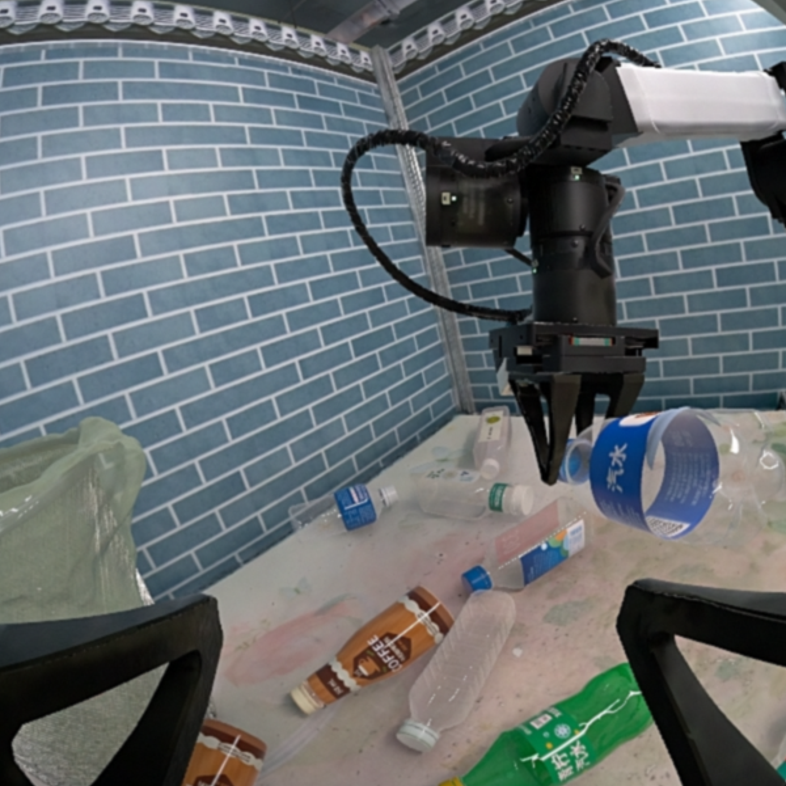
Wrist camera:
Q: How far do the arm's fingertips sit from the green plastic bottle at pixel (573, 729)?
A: 22.8 centimeters
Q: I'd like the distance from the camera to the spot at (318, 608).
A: 41.2 centimeters
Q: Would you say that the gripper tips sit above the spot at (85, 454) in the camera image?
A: no
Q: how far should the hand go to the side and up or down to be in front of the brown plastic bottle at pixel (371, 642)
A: 2.6 centimeters to the left / 19.9 centimeters down
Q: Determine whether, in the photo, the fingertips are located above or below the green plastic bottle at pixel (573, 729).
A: above
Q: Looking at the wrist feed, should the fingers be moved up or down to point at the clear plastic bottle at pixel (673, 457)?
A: up
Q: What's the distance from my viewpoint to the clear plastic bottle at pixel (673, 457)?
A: 13.2 centimeters
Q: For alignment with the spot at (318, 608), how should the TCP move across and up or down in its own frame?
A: 9.4 centimeters to the left / 25.4 centimeters down
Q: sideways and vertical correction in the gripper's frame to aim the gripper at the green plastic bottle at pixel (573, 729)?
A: 10.4 centimeters to the right / 18.2 centimeters down
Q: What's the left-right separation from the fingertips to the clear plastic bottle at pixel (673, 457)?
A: 10.1 centimeters to the right
